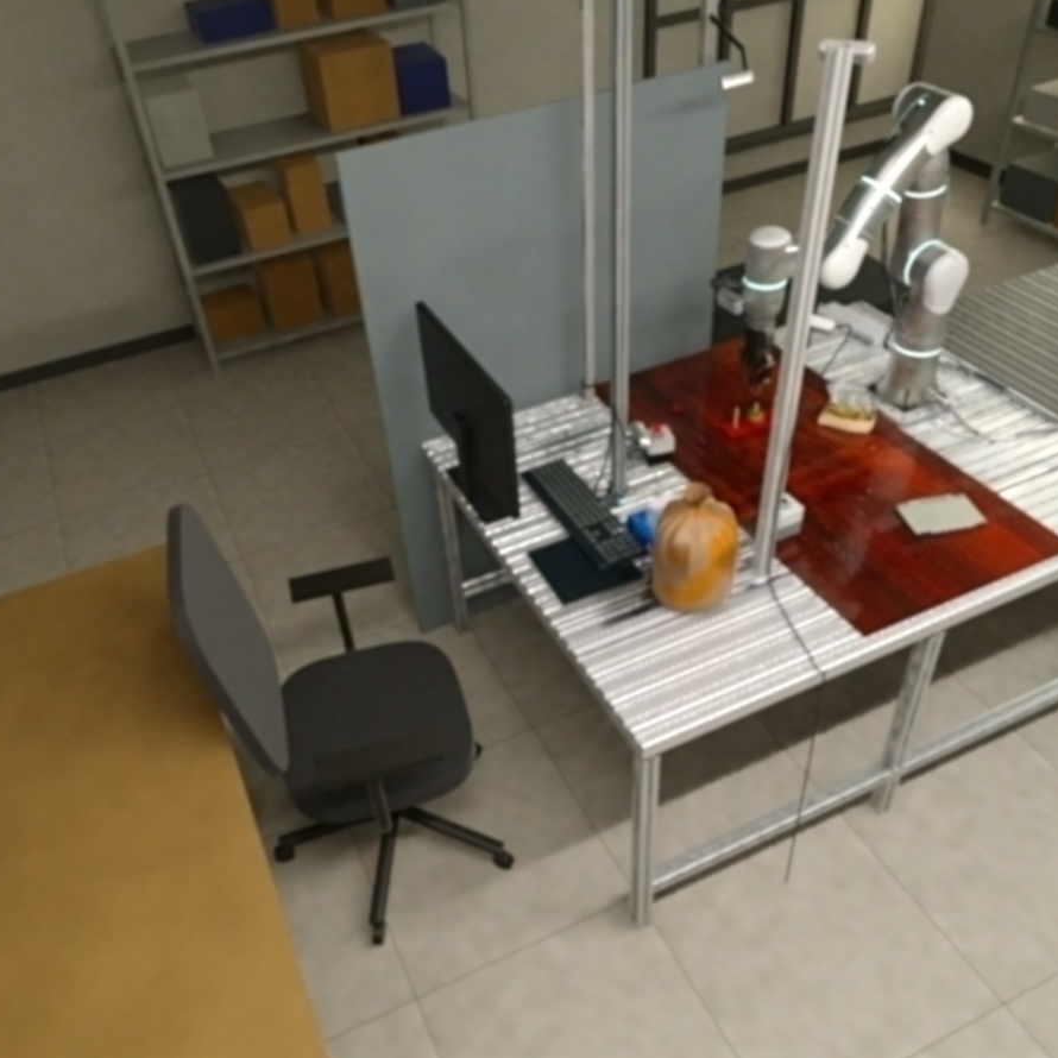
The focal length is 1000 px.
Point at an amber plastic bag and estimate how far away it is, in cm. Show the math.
Position in the image: (691, 535)
Endpoints: (696, 484), (696, 612)
Size in the image = 612 - 484 = 128 px
Actual size ~ 28.7 cm
Depth = focal length * actual size / size in the image = 1000 * 28.7 / 128 = 224.2 cm
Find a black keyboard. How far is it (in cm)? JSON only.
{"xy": [558, 482], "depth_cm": 260.5}
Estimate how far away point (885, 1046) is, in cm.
221.3
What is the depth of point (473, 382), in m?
2.28
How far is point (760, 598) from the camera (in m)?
2.25
